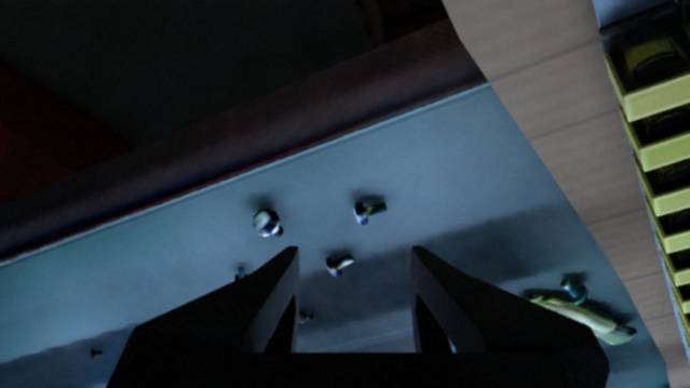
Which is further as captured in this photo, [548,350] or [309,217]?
[309,217]

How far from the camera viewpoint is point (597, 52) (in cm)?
17.6

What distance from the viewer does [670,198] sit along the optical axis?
0.613 feet

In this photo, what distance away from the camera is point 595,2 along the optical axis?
158mm

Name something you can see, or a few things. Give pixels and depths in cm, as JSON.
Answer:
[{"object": "loose screw", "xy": [361, 211], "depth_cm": 22.6}, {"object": "yellow transformer", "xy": [644, 76], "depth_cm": 15.6}]

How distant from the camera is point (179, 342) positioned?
97 millimetres

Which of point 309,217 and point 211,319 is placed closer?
point 211,319

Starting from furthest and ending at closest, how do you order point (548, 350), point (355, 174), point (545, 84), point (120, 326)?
point (120, 326), point (355, 174), point (545, 84), point (548, 350)

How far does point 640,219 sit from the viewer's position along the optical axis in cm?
23.6

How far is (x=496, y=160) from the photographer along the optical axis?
0.703 feet

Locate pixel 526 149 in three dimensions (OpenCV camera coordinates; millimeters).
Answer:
(61, -15, 210)

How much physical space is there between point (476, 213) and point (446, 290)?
116 millimetres

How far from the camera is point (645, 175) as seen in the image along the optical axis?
0.192 meters

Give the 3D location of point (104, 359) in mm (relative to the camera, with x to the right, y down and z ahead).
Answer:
(-130, 89, 334)

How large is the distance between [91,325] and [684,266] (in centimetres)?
26.2

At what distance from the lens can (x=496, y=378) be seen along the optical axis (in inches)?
3.60

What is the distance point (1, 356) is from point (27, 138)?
78.2 cm
